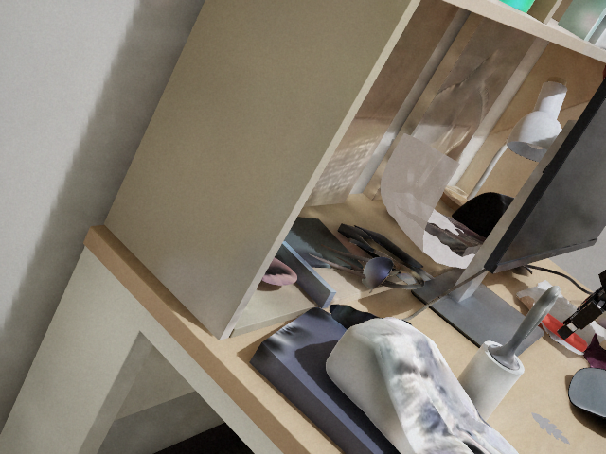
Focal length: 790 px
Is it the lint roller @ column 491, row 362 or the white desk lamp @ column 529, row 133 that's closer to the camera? The lint roller.
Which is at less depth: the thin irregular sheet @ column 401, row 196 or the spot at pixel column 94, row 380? The spot at pixel column 94, row 380.
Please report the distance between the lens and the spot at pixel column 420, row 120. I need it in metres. 1.54 meters.
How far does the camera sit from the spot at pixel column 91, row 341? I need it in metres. 1.07 meters.
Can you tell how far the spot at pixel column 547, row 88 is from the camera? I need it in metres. 1.63 meters.
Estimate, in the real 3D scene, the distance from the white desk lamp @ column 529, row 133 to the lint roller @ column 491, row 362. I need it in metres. 0.69 meters.
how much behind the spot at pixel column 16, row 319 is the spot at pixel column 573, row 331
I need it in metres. 0.42 meters.
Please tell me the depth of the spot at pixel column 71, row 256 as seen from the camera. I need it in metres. 1.07 meters.
